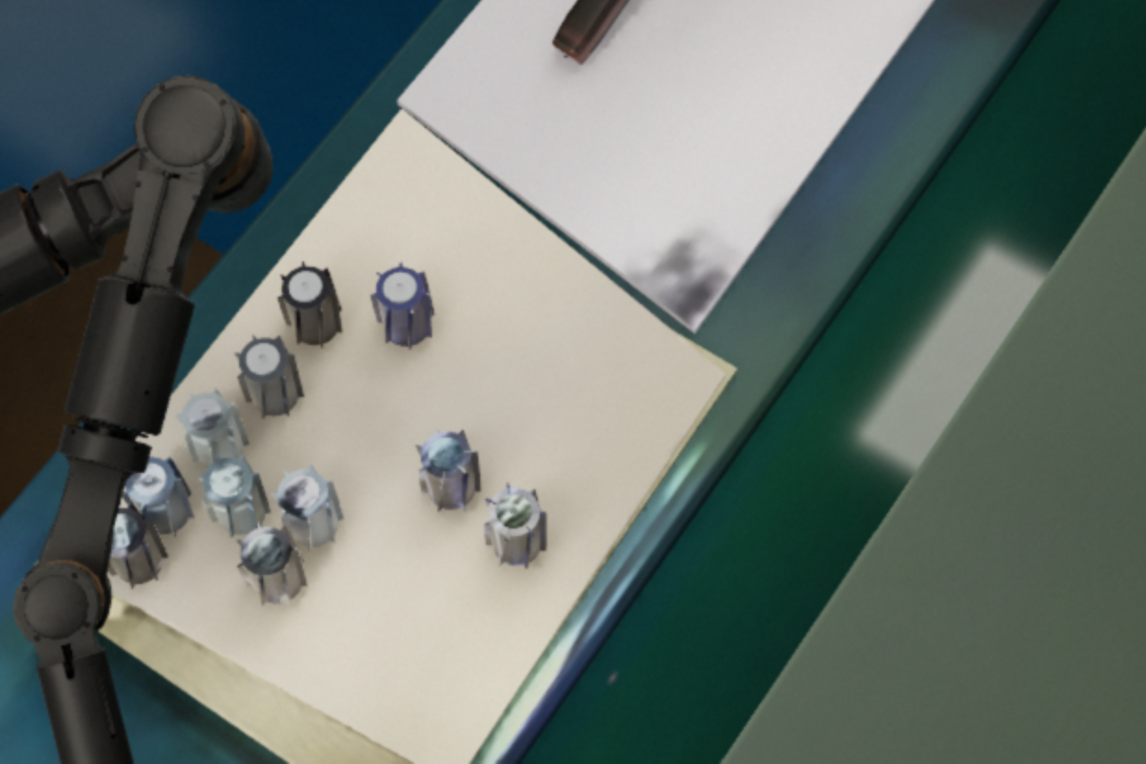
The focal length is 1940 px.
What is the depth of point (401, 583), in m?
1.542
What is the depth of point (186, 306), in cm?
120.9
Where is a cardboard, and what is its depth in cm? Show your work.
Pixel: (342, 744)
Opposite edges: (234, 726), (261, 679)
Apparent size = sqrt((261 - 234)**2 + (726 - 679)**2) = 54 px
Actual size ~ 4.2 cm
Depth = focal length * actual size / apparent size = 1940 * 4.2 / 54 = 150.9 cm
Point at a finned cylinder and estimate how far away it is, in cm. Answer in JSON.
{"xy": [451, 462], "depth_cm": 150.6}
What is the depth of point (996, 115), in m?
1.714
